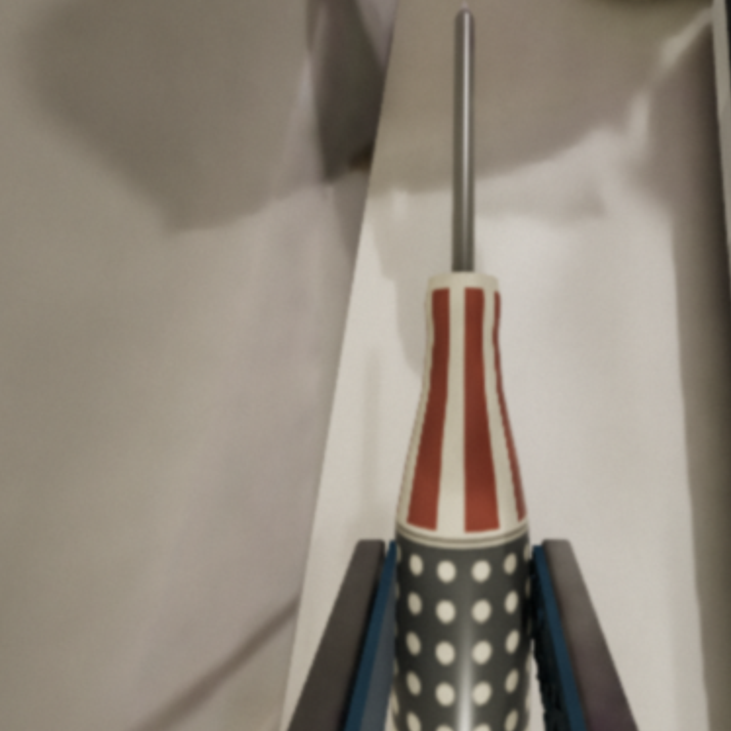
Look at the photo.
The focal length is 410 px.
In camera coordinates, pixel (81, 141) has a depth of 5.8 inches.
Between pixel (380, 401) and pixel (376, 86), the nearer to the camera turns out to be pixel (380, 401).
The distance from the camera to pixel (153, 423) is 7.3 inches.
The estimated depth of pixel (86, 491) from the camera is 6.9 inches.
